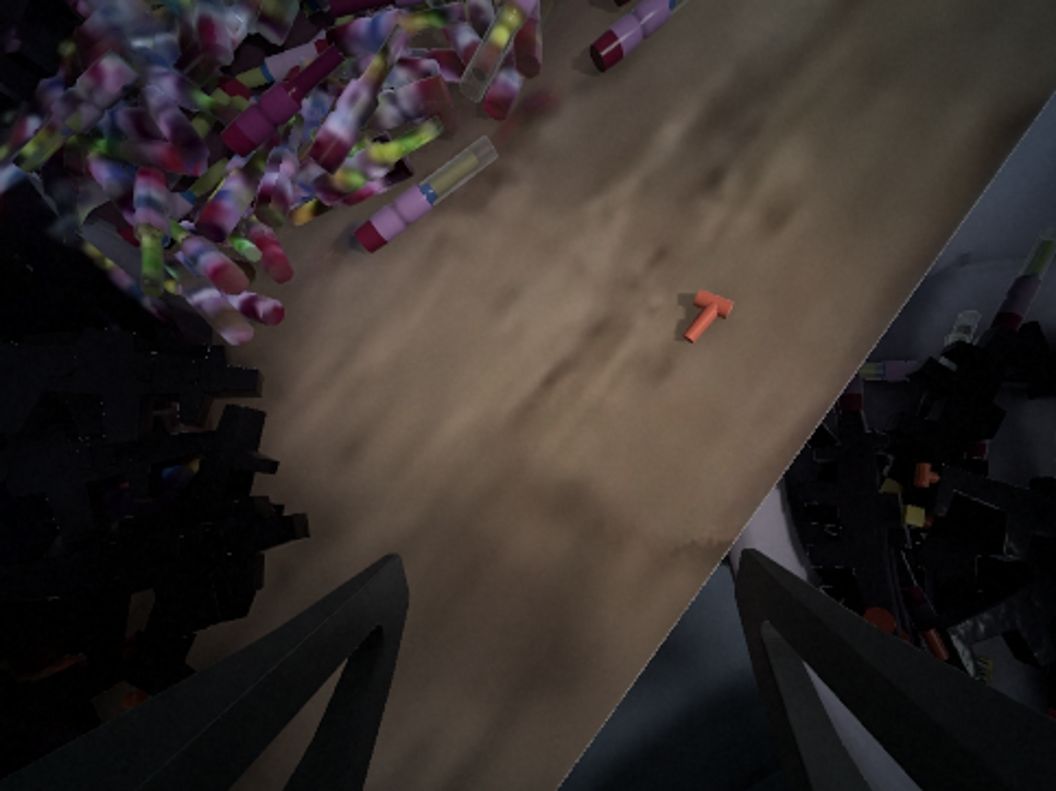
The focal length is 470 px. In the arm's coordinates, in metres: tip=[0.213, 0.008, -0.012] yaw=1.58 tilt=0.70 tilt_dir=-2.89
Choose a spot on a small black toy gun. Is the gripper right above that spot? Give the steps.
Small black toy gun: at (1008, 534)
Spot straight below the gripper: (598, 557)
Error right in the image: about 0.160 m
Error up in the image: about 0.004 m
Image right, in the arm's axes = (cos(yaw), sin(yaw)) = (cos(1.58), sin(1.58)) = (-0.009, 1.000)
Image up, in the arm's axes = (-sin(yaw), cos(yaw)) = (-1.000, -0.009)
Move = error right * image right + error up * image up = 0.160 * (-0.009, 1.000) + 0.004 * (-1.000, -0.009) = (-0.005, 0.160) m
Goal = tip + move = (0.213, 0.008) + (-0.005, 0.160) = (0.208, 0.168) m
Distance to move = sqrt((-0.005)^2 + 0.160^2) = 0.160 m
Lined up (within 0.02 m)? 0.160 >= 0.02, so no
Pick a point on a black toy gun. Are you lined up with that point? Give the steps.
Black toy gun: at (189, 604)
Spot straight below the gripper: (598, 557)
Error right in the image: about -0.127 m
Error up in the image: about -0.013 m
Image right, in the arm's axes = (cos(yaw), sin(yaw)) = (cos(1.58), sin(1.58)) = (-0.009, 1.000)
Image up, in the arm's axes = (-sin(yaw), cos(yaw)) = (-1.000, -0.009)
Move = error right * image right + error up * image up = -0.127 * (-0.009, 1.000) + (-0.013) * (-1.000, -0.009) = (0.014, -0.127) m
Goal = tip + move = (0.213, 0.008) + (0.014, -0.127) = (0.227, -0.119) m
Distance to move = sqrt(0.014^2 + (-0.127)^2) = 0.128 m
Lined up (within 0.02 m)? 0.128 >= 0.02, so no
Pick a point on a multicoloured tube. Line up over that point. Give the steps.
Multicoloured tube: at (106, 84)
Spot straight below the gripper: (598, 557)
Error right in the image: about -0.170 m
Error up in the image: about 0.172 m
Image right, in the arm's axes = (cos(yaw), sin(yaw)) = (cos(1.58), sin(1.58)) = (-0.009, 1.000)
Image up, in the arm's axes = (-sin(yaw), cos(yaw)) = (-1.000, -0.009)
Move = error right * image right + error up * image up = -0.170 * (-0.009, 1.000) + 0.172 * (-1.000, -0.009) = (-0.170, -0.172) m
Goal = tip + move = (0.213, 0.008) + (-0.170, -0.172) = (0.043, -0.164) m
Distance to move = sqrt((-0.170)^2 + (-0.172)^2) = 0.242 m
Lined up before moving (within 0.02 m)? 0.242 >= 0.02, so no
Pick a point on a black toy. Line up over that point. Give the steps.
Black toy: at (967, 396)
Spot straight below the gripper: (598, 557)
Error right in the image: about 0.162 m
Error up in the image: about 0.066 m
Image right, in the arm's axes = (cos(yaw), sin(yaw)) = (cos(1.58), sin(1.58)) = (-0.009, 1.000)
Image up, in the arm's axes = (-sin(yaw), cos(yaw)) = (-1.000, -0.009)
Move = error right * image right + error up * image up = 0.162 * (-0.009, 1.000) + 0.066 * (-1.000, -0.009) = (-0.067, 0.161) m
Goal = tip + move = (0.213, 0.008) + (-0.067, 0.161) = (0.146, 0.169) m
Distance to move = sqrt((-0.067)^2 + 0.161^2) = 0.174 m
Lined up before moving (within 0.02 m)? 0.174 >= 0.02, so no
